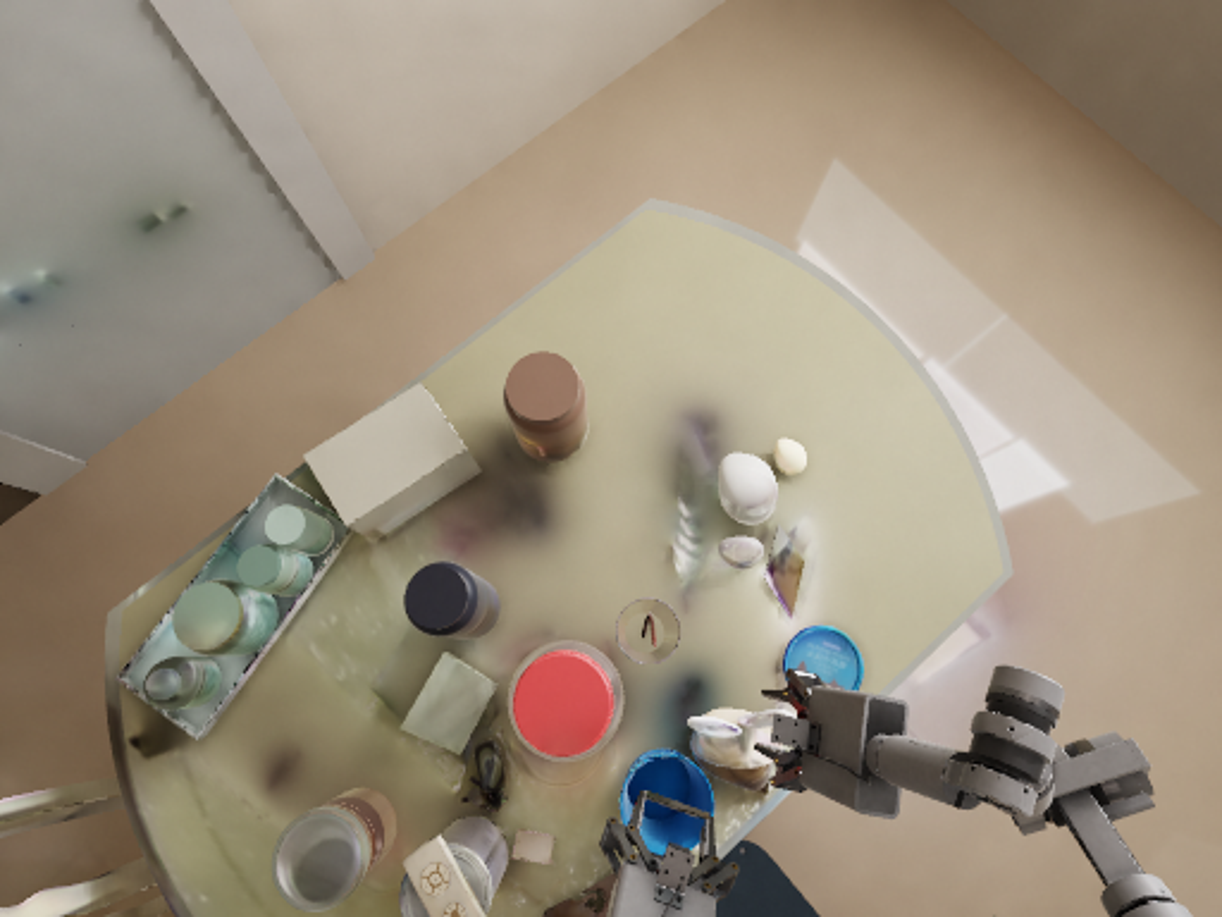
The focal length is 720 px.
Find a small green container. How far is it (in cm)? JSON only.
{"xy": [316, 538], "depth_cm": 102.6}
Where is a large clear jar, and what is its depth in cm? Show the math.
Location: (547, 715)
Edges: (563, 649), (563, 757)
Apparent span = 757 − 649 = 108 px
Actual span ≈ 12.0 cm
Distance = focal length × actual span / apparent span = 720 × 12.0 / 108 = 80.0 cm
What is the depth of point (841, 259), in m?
2.09
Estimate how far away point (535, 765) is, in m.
1.02
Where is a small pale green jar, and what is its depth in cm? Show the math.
Location: (165, 679)
Edges: (182, 657), (182, 709)
Apparent span = 709 − 657 = 52 px
Actual span ≈ 6.7 cm
Distance = focal length × actual span / apparent span = 720 × 6.7 / 52 = 92.8 cm
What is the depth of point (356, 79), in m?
1.59
